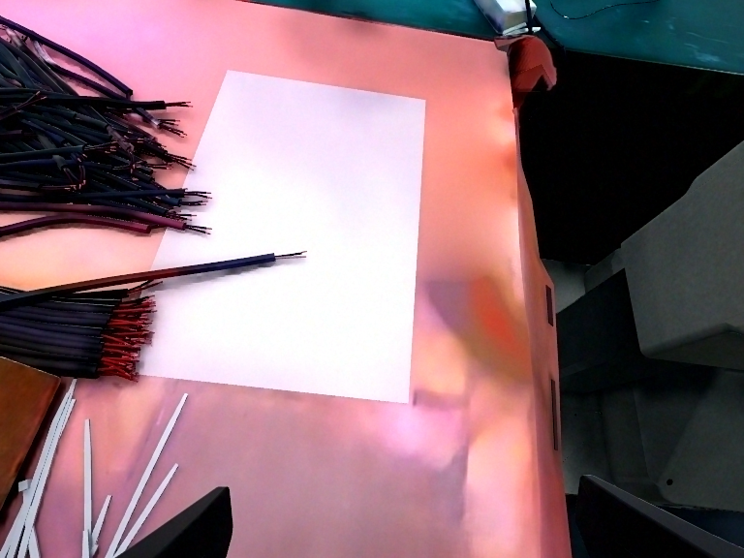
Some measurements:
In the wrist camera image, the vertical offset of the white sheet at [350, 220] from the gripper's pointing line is 5.3 cm up.
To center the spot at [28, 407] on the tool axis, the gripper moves 20.6 cm left and 4.4 cm down.
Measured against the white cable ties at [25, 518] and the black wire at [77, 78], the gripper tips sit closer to the white cable ties.
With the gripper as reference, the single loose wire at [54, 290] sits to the left.
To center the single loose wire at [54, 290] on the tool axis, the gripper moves 21.3 cm left and 1.5 cm up.
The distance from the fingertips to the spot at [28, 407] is 24.1 cm.
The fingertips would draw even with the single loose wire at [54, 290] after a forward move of 15.6 cm.
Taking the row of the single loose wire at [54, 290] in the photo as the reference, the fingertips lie below it.
